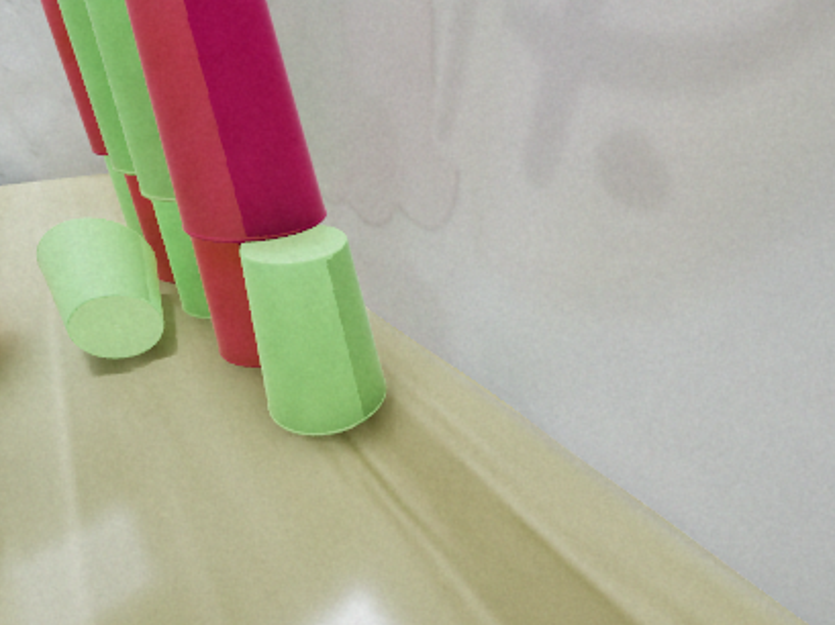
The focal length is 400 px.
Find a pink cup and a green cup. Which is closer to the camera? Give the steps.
Pink cup: at (243, 141), depth ≈ 14.4 cm
Green cup: at (119, 268), depth ≈ 23.1 cm
Compare the depths: 14.4 < 23.1
Closer: pink cup
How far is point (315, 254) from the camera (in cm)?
15.5
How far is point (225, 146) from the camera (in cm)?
14.3
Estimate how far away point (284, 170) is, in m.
0.157
